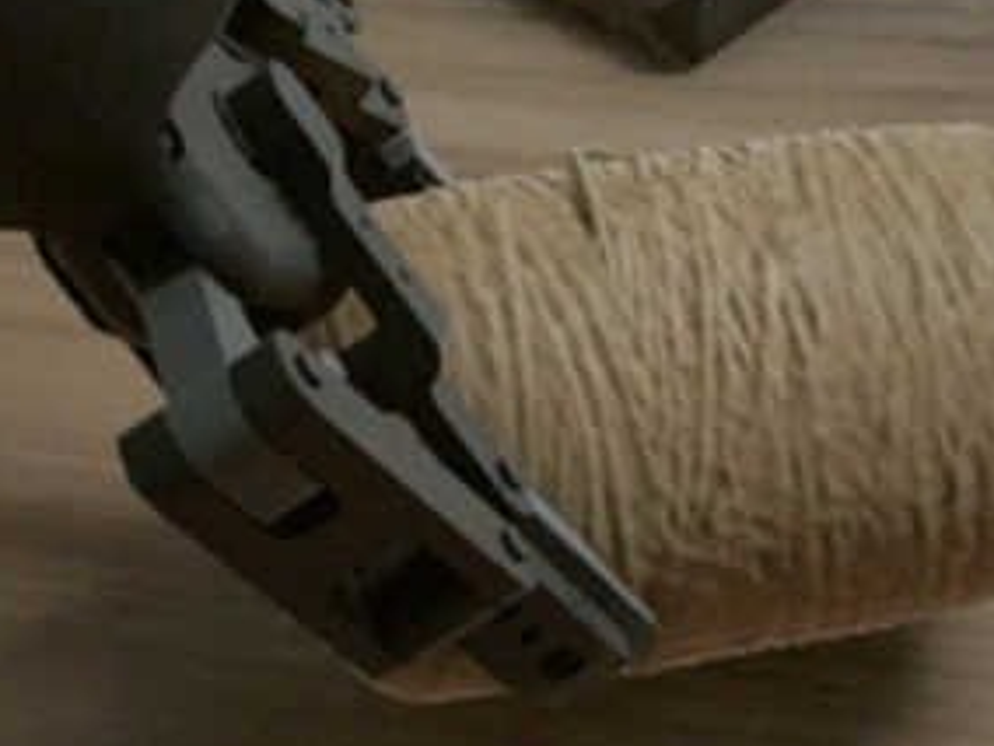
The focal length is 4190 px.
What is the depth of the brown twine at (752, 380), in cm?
59.9
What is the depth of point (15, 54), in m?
0.49
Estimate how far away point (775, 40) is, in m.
0.75
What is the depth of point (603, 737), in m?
0.63
